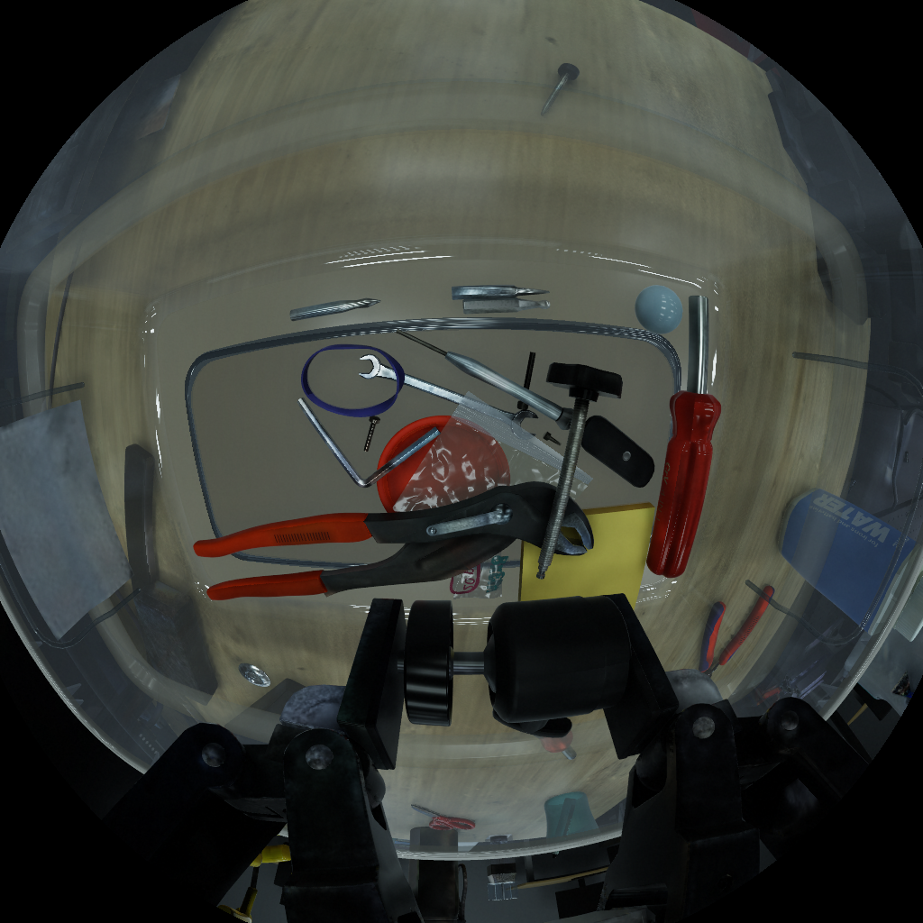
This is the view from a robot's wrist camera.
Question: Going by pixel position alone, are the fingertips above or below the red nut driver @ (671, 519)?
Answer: below

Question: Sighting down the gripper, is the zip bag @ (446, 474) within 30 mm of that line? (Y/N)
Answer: Y

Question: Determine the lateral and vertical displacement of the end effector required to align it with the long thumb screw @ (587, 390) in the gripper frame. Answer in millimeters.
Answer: right by 43 / up by 50

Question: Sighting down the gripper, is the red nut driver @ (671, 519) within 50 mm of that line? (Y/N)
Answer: N

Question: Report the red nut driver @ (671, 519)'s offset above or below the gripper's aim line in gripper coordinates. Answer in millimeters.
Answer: down by 14

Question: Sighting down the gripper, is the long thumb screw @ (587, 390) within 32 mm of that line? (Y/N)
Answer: N

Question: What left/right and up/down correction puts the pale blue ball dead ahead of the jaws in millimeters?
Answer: right by 81 / up by 89

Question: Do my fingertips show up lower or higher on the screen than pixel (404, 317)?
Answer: lower

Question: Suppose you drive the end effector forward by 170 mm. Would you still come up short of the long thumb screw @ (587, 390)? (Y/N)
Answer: N

